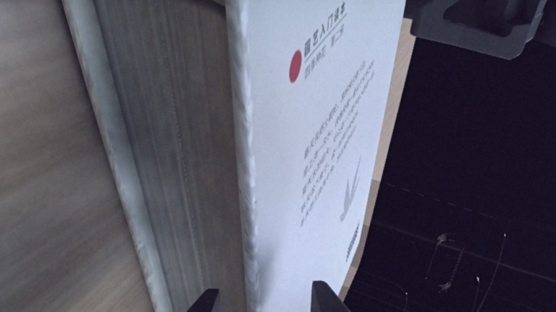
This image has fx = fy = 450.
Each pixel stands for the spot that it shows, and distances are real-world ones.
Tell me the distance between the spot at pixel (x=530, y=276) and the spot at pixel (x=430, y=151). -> 2.2 feet or so.
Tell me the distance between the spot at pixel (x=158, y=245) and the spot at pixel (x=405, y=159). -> 5.3 feet or so.
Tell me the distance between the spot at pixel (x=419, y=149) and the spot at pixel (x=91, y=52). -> 5.4 feet or so.
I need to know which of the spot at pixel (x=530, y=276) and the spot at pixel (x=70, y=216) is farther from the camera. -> the spot at pixel (x=530, y=276)
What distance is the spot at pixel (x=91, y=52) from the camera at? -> Maybe 0.3 feet.
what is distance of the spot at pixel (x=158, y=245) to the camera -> Maybe 0.4 feet.
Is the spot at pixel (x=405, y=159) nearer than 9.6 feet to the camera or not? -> yep
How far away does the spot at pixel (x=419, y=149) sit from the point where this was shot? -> Roughly 5.3 feet from the viewpoint.
